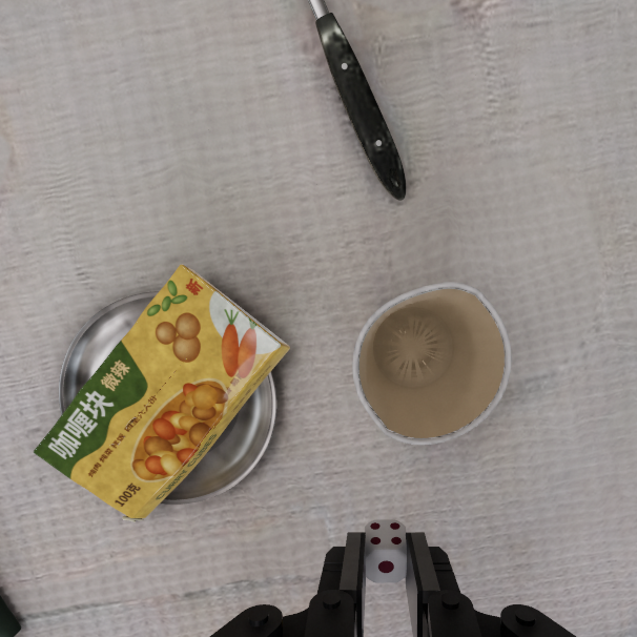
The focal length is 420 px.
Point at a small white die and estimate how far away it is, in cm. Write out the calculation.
Location: (387, 554)
Endpoints: (366, 551), (406, 550)
Size in pixels = sqrt((406 - 366)^2 + (551 - 550)^2) = 40 px
Physical size: about 1.5 cm
Depth = focal length * physical size / size in pixels = 420 * 1.5 / 40 = 15.8 cm
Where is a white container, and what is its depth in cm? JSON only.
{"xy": [433, 395], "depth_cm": 25.3}
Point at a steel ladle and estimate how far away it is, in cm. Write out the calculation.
Location: (362, 116)
Endpoints: (333, 80), (361, 68)
Size in pixels = sqrt((361 - 333)^2 + (80 - 68)^2) = 30 px
Physical size: about 1.8 cm
Depth = focal length * physical size / size in pixels = 420 * 1.8 / 30 = 25.2 cm
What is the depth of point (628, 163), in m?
0.267
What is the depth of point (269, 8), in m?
0.255
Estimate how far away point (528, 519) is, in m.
0.294
